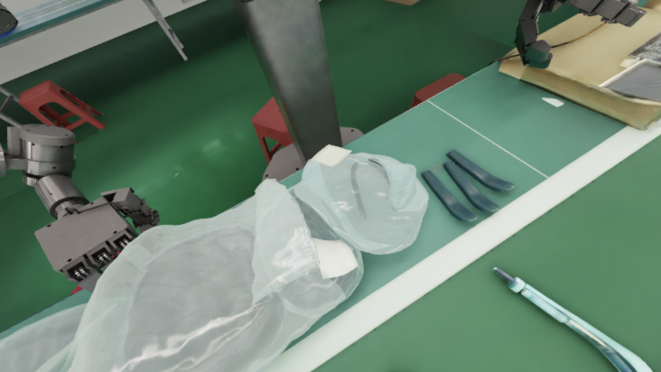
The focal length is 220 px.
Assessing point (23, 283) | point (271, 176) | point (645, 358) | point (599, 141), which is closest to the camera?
point (645, 358)

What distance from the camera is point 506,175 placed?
16.54 inches

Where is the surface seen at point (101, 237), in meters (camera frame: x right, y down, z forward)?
(-0.359, 0.081, 0.340)

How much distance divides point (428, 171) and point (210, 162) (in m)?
1.711

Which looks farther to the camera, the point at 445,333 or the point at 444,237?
the point at 444,237

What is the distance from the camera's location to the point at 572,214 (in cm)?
37.2

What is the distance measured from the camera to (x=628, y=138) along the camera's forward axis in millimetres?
420

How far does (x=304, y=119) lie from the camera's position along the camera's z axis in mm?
599

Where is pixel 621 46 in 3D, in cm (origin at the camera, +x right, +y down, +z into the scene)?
(69.9, -33.5, 54.7)

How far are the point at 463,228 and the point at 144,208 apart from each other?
0.589m

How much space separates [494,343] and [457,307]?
2.16 inches

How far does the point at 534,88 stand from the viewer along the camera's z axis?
20.79 inches

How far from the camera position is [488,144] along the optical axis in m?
0.463

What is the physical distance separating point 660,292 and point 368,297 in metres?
0.384

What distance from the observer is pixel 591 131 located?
0.441 m

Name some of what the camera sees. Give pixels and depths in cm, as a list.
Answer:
- dark blue cover (479, 176): 41.7 cm
- clear plastic bag (356, 190): 41.3 cm

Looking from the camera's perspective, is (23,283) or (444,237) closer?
(444,237)

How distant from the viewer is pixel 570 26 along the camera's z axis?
2.040ft
